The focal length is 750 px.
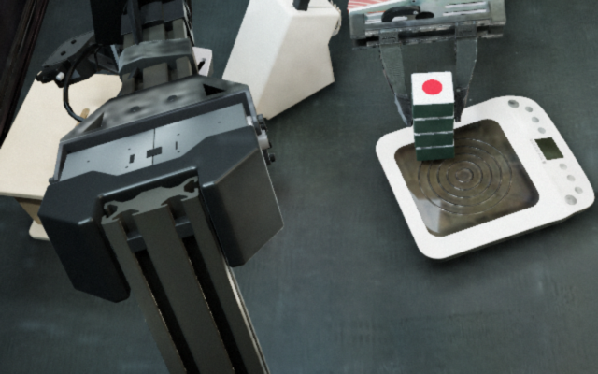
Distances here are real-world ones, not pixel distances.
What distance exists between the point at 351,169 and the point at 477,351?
234 mm

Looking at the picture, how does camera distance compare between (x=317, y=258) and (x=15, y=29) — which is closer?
(x=317, y=258)

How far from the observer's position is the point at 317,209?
2.581ft

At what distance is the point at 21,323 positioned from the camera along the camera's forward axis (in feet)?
2.516

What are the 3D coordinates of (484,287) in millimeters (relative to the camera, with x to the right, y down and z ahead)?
(176, 95, 714)

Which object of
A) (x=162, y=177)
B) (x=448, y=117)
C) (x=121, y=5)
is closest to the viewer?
(x=162, y=177)

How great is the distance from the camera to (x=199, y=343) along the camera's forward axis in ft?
1.079

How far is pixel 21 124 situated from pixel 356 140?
35.1 cm

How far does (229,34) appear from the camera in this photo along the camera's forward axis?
943mm

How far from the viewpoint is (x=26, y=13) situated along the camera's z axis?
3.255 ft

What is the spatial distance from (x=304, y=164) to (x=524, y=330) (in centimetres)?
28.7

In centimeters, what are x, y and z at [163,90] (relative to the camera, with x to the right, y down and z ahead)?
(-7.2, -5.1, 40.0)

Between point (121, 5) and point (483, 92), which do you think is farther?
point (483, 92)

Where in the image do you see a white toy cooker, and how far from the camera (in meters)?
[457,196], 0.731 meters

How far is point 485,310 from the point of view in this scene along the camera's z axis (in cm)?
70.1

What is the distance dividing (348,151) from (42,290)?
13.96 inches

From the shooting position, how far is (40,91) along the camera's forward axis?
787 mm

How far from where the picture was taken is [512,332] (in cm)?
68.6

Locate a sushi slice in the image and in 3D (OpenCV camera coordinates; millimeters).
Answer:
(418, 124), at (111, -58, 699)
